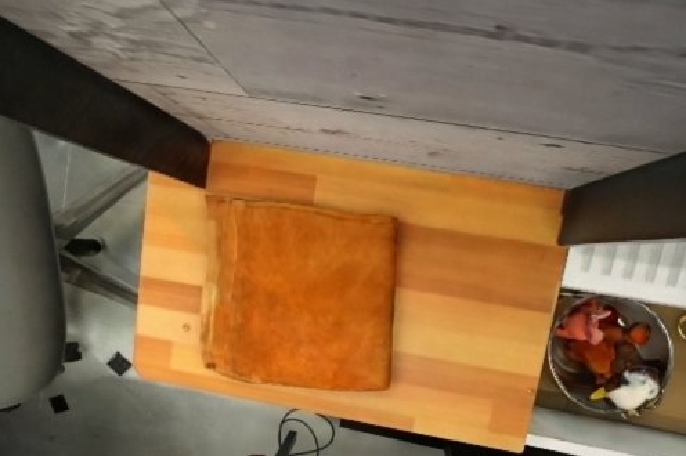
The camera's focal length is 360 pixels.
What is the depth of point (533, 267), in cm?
32.0
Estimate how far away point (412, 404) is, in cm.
34.2
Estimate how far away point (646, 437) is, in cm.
38.4
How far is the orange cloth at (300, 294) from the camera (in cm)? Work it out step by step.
Physical span ≈ 18.5 cm
Edge pixels: (204, 290), (395, 299)
Span in the image = √((395 - 204)² + (299 - 290)²) = 191 px
Depth = focal length × physical span / span in the image = 360 × 18.5 / 191 = 34.9 cm
